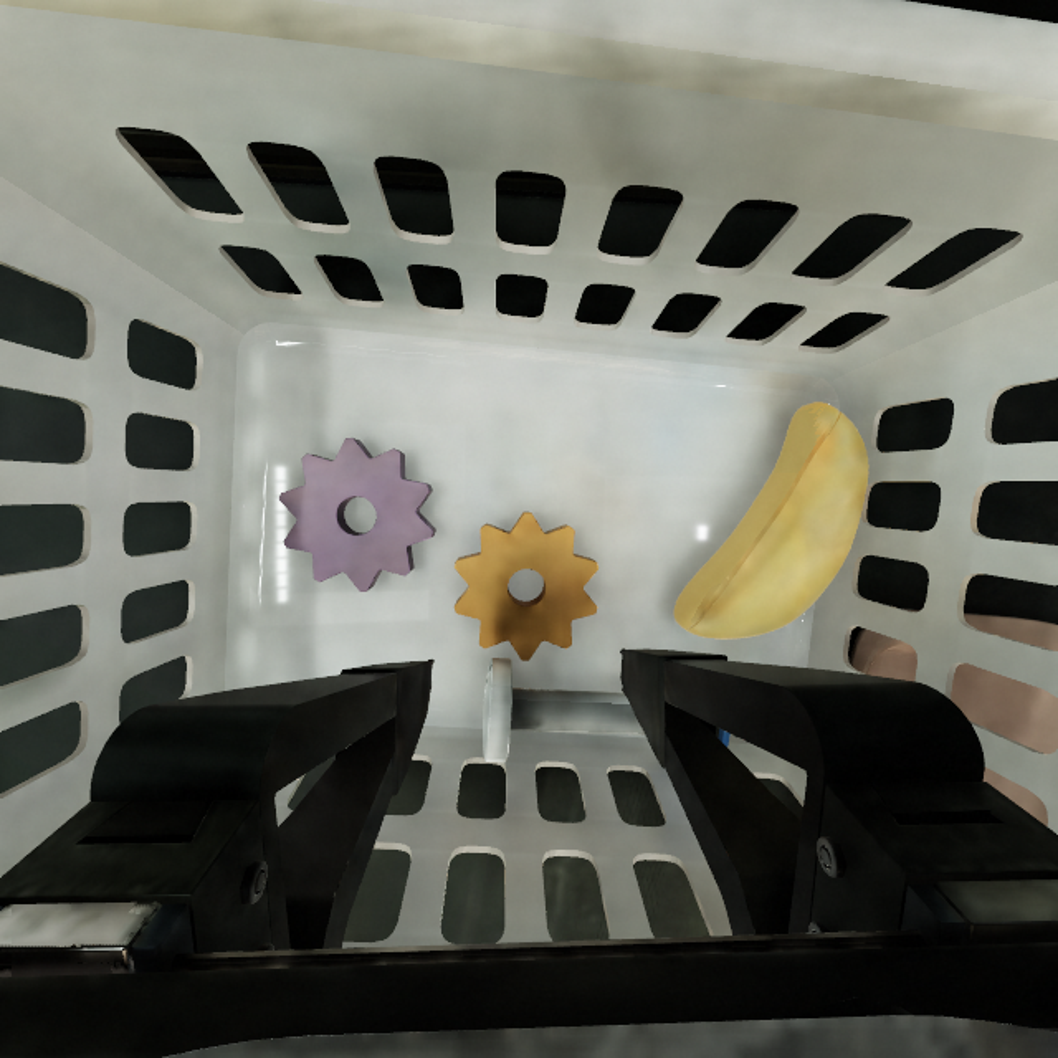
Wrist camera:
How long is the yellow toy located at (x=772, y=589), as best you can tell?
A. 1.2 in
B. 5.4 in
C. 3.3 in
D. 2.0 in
C
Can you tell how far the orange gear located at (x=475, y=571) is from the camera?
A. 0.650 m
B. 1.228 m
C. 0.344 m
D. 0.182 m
D
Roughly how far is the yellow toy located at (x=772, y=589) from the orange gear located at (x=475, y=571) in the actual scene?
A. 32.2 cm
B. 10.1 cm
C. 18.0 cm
B
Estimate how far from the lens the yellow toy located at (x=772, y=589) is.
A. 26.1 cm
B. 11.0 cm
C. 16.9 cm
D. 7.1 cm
C
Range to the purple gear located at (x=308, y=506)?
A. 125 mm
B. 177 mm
B
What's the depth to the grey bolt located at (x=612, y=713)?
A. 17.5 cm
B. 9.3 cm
A
